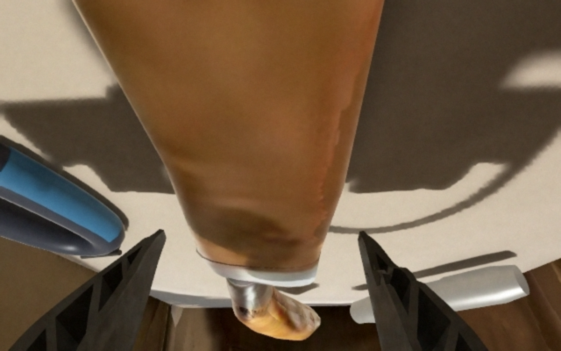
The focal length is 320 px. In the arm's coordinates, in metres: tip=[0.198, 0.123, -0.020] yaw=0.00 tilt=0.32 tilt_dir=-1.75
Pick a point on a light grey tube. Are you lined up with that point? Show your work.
Light grey tube: pixel (486, 290)
Where the gripper would land: (264, 208)
Offset right in the image ≈ 0.121 m
Offset up in the image ≈ -0.081 m
Image right, in the arm's axes = (cos(yaw), sin(yaw)) = (cos(0.00), sin(0.00)) = (1.000, 0.000)
Image up, in the arm's axes = (-sin(yaw), cos(yaw)) = (0.000, 1.000)
Move = offset right · image right + offset up · image up = 0.121 · (1.000, 0.000) + (-0.081) · (0.000, 1.000) = (0.121, -0.081) m
Goal = tip + move = (0.198, 0.123) + (0.121, -0.081) = (0.319, 0.042) m
Length of the move = √(0.121² + (-0.081)²) = 0.146 m
Lined up (within 0.02 m)? 0.146 ≥ 0.02, so no
